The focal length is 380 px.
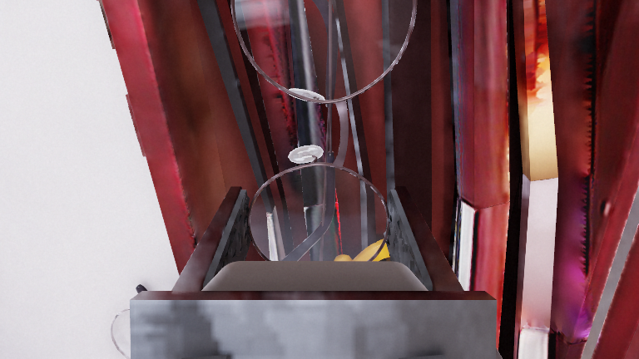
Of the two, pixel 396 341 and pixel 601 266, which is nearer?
pixel 396 341

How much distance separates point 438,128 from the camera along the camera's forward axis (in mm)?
206

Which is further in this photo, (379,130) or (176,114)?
(379,130)

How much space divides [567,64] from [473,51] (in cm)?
7.0

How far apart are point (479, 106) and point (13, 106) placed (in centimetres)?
22.3

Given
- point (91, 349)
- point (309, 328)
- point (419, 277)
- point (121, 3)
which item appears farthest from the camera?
point (91, 349)

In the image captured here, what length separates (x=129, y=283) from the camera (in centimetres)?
23.6

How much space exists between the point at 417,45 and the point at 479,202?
0.271 ft

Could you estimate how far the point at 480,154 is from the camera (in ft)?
0.586

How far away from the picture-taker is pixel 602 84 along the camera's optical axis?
0.592ft

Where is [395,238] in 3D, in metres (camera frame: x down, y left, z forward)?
(0.020, -0.025, 0.125)

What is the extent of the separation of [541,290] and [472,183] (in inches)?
3.78

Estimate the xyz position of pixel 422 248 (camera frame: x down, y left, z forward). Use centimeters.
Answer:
(1.9, -2.9, 10.5)

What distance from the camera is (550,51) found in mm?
194

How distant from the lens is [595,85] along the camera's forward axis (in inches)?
7.26

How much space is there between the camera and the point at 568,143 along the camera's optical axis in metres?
0.204

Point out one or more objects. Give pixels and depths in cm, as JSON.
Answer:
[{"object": "slim slab", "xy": [527, 58], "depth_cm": 18.1}]

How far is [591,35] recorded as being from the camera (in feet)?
0.593
